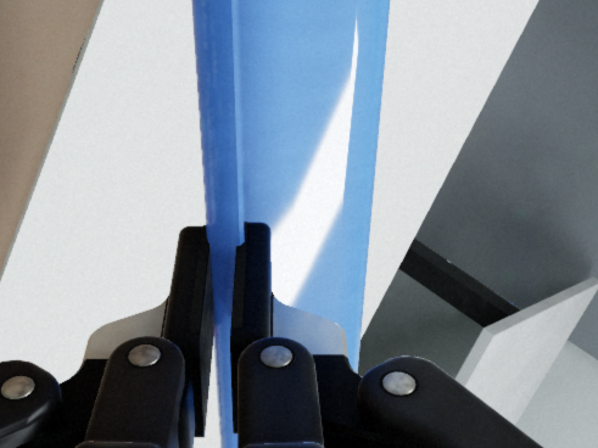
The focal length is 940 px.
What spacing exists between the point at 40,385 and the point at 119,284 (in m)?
0.577

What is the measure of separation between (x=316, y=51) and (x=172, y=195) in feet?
1.759

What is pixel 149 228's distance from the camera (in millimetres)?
697

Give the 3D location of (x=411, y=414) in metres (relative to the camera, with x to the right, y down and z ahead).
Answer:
(0.016, 0.027, 0.134)

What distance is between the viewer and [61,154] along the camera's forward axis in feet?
1.903

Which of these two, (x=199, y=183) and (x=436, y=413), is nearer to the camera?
(x=436, y=413)

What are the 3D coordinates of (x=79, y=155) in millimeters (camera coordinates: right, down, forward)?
(-140, -44, 594)

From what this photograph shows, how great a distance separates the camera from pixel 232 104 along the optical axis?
0.501ft

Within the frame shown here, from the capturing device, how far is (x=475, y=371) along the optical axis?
1.870m

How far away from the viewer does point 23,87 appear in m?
0.531

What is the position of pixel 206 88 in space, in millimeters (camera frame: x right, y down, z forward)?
(-15, -22, 151)

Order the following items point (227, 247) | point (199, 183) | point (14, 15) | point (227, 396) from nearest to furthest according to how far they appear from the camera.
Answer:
point (227, 247)
point (227, 396)
point (14, 15)
point (199, 183)

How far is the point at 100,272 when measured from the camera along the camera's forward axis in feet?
2.230

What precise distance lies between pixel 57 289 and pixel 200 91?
52.6cm

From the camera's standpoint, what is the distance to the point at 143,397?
0.136 metres

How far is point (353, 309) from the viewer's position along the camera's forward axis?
0.720 ft

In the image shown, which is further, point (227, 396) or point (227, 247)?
point (227, 396)

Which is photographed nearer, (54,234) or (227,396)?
(227,396)

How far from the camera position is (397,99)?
89.6 cm

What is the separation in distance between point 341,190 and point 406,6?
650 millimetres

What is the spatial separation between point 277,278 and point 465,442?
0.081 meters

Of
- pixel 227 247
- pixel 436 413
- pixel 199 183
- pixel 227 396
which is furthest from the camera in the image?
pixel 199 183

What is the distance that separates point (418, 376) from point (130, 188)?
53.2 centimetres
